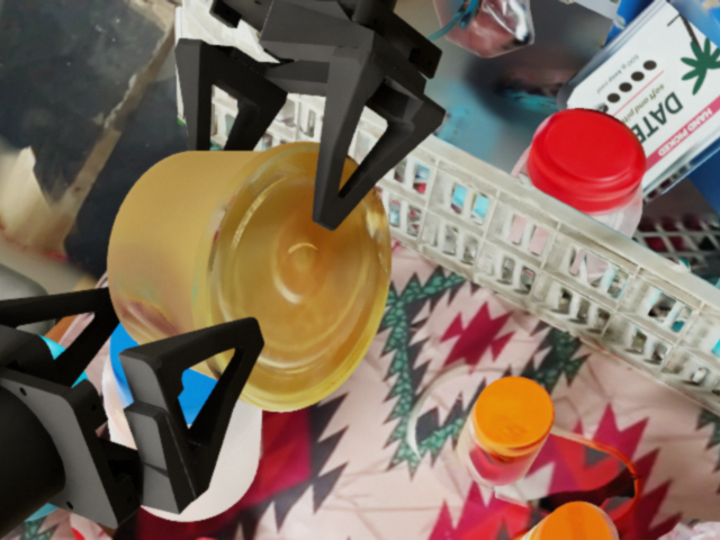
more distant: the small orange-lidded jar @ (480,468) or the point at (347,116) = small orange-lidded jar @ (480,468)
the point at (476,125) or the point at (601,251) farther away = point at (476,125)
camera depth of the point at (527,183) (m) = 0.918
distance from camera to the point at (583,125) (m) = 0.961
